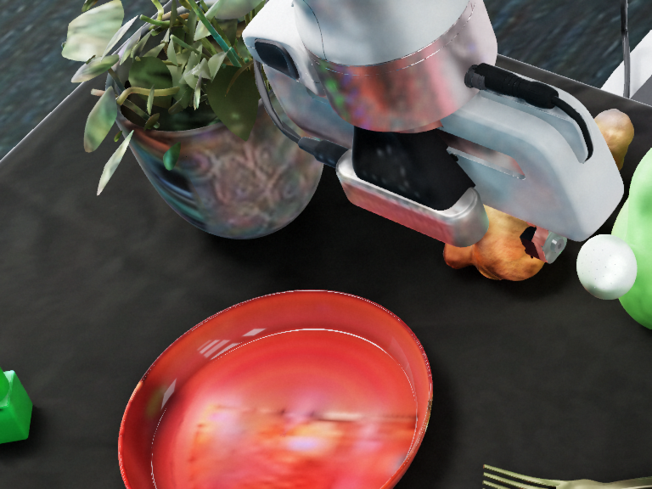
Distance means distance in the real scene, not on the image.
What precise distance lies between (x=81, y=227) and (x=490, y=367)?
0.342 meters

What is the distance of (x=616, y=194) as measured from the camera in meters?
1.007

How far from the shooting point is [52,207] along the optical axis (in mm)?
1474

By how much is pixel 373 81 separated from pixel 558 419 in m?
0.329

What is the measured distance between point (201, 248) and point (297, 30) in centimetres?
43.3

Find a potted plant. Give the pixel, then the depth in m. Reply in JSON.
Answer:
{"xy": [221, 154], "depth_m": 1.298}

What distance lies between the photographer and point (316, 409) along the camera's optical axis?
1.273 meters

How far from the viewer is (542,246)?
1.060 metres

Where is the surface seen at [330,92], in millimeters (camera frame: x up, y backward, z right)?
(73, -998, 2)

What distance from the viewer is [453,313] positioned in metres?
1.300

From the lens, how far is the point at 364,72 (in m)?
0.966

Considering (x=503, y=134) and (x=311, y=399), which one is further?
(x=311, y=399)

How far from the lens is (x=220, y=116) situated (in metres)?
1.255

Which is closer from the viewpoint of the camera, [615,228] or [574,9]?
[615,228]

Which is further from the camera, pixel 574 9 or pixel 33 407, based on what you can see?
pixel 574 9

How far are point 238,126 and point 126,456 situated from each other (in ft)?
0.696

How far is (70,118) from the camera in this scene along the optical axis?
1538 mm

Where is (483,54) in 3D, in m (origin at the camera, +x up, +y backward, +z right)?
(0.091, -0.989, 0.075)
